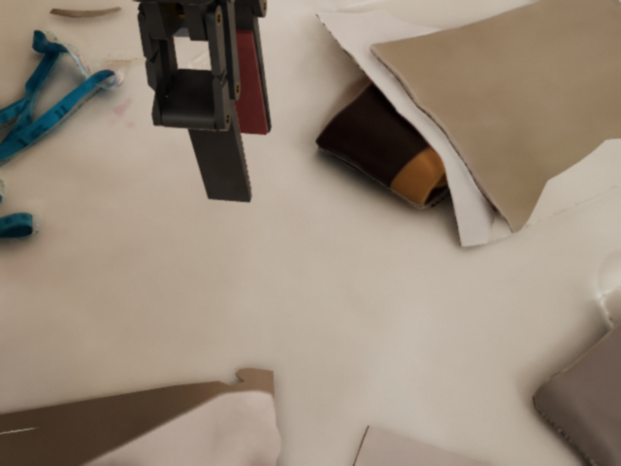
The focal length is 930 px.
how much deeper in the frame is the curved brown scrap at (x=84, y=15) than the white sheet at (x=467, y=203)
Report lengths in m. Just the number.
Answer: 0.099
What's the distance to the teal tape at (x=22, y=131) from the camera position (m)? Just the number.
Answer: 0.605
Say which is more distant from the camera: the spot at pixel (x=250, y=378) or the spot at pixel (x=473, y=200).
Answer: spot at pixel (x=473, y=200)
